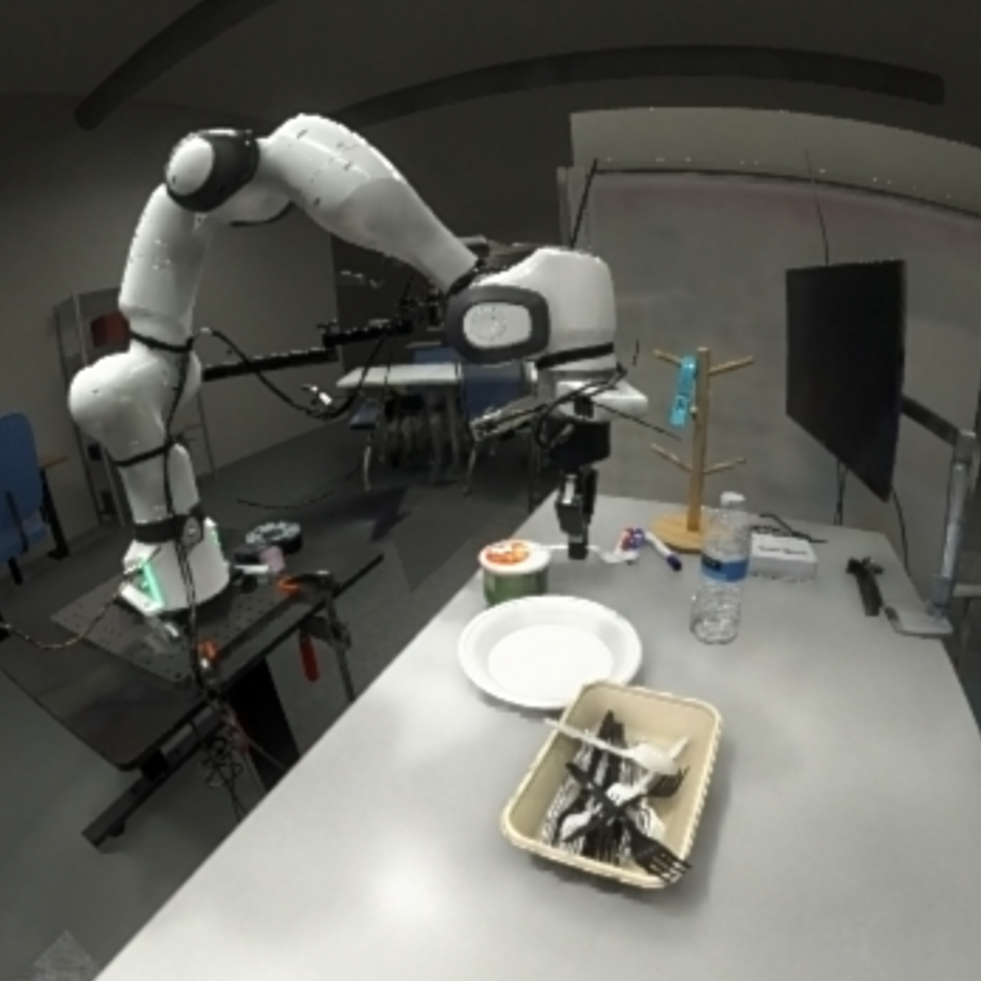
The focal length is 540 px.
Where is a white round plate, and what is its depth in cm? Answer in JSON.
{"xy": [558, 634], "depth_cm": 71.8}
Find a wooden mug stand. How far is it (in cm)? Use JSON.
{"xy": [677, 530], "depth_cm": 97.4}
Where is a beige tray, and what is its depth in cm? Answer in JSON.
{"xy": [665, 711], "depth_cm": 52.4}
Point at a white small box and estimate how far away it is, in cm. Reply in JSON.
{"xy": [795, 552], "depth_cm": 82.1}
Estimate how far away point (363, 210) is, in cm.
48.6
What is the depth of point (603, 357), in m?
0.524
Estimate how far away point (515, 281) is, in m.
0.501
